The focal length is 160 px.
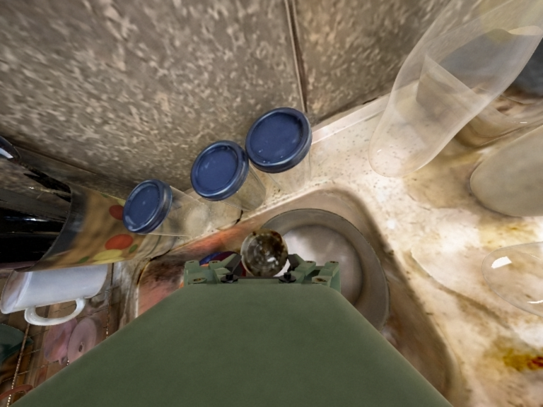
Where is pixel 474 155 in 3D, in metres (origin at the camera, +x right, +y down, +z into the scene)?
(0.273, -0.064, 0.215)

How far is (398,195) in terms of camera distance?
0.229 meters

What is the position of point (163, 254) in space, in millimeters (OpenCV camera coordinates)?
(-226, 107, 333)

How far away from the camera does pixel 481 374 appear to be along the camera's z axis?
160 mm

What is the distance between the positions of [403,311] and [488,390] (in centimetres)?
8.4

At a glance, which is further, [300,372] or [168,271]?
[168,271]

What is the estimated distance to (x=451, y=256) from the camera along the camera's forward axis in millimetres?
192

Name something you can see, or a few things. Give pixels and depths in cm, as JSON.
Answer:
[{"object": "clear jar", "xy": [182, 222], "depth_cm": 25.4}, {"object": "sink strainer", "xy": [260, 251], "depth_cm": 19.8}, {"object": "clear bottle", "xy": [504, 34], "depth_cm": 8.6}]

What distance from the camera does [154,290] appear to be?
1.153ft

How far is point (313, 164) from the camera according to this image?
284mm

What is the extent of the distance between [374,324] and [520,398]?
0.425 ft

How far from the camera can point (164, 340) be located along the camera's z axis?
4.2 centimetres

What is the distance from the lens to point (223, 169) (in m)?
0.206

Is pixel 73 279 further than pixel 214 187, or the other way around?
pixel 73 279

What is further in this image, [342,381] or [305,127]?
[305,127]

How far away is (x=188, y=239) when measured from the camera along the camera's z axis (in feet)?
1.053

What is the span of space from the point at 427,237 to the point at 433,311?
84mm

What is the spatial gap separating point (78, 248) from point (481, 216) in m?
0.493
